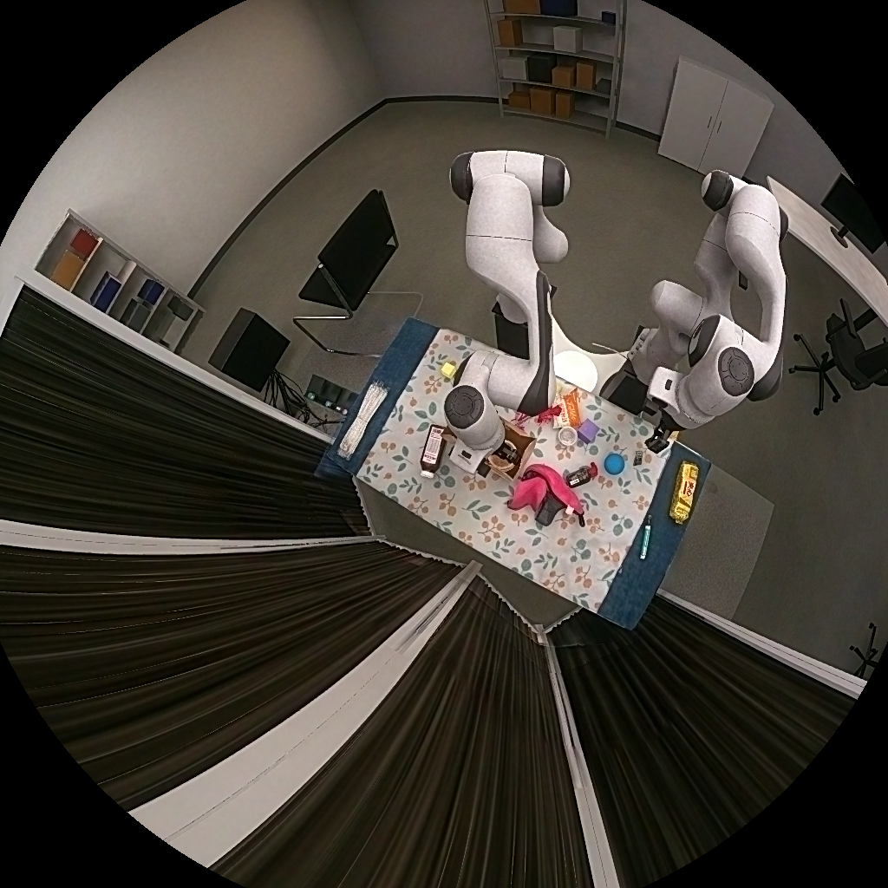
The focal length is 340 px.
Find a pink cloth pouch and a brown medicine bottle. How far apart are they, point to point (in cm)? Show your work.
Pink cloth pouch: pixel (535, 487), depth ≈ 87.2 cm
Brown medicine bottle: pixel (427, 459), depth ≈ 100.6 cm
Difference in the image plane ≈ 30.5 cm
Depth difference = 100.6 - 87.2 = 13.4 cm
Straight-line distance = √(difference in the image plane² + depth difference²) = √(30.5² + 13.4²) = 33.3 cm
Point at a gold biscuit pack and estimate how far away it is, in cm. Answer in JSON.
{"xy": [682, 500], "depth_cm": 82.0}
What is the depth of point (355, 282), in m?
1.389
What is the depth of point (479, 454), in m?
0.659
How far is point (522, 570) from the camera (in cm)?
92.2
